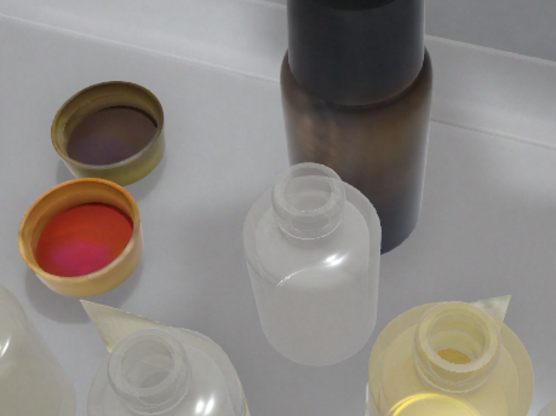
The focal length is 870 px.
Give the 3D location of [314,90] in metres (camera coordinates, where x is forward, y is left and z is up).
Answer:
(0.151, -0.006, 0.020)

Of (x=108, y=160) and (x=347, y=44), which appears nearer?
(x=347, y=44)

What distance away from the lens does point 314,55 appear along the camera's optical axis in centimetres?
14.5

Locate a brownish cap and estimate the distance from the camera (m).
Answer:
(119, 144), 0.210 m

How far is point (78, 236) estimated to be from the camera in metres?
0.196

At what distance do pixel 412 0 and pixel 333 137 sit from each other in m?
0.029

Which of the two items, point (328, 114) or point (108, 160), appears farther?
point (108, 160)

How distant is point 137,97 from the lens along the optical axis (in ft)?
0.697

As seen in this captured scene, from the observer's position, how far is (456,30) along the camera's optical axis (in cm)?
23.1

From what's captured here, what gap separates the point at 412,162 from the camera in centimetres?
16.8

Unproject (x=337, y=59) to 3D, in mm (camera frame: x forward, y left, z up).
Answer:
(143, -10, 24)

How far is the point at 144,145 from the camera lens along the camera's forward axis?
0.209 metres

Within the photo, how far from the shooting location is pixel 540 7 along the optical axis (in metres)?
0.233

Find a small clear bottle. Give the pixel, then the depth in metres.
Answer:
(175, 387), 0.130 metres

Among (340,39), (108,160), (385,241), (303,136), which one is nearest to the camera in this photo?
(340,39)

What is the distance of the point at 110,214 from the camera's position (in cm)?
19.9

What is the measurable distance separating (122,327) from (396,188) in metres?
0.059

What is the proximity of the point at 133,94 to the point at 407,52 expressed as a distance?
8.8 cm
